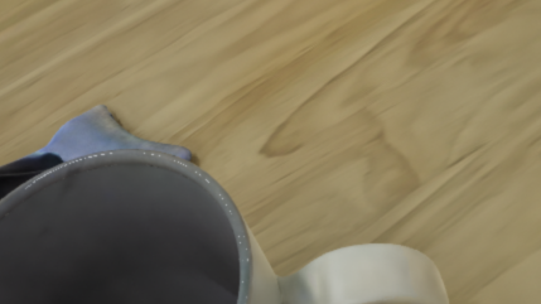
(1) What depth does the camera see the spot at (339, 172) at? A rough figure will do. Reply in plain English.
Solution: About 0.34 m from the camera.
(2) Quick one: depth of the spot at (418, 221)? A rough figure will do. Reply in plain English.
Solution: About 0.31 m from the camera.
(3) i need the depth for the spot at (197, 22)
A rough figure will do. Reply in plain English.
Solution: Depth: 0.42 m.
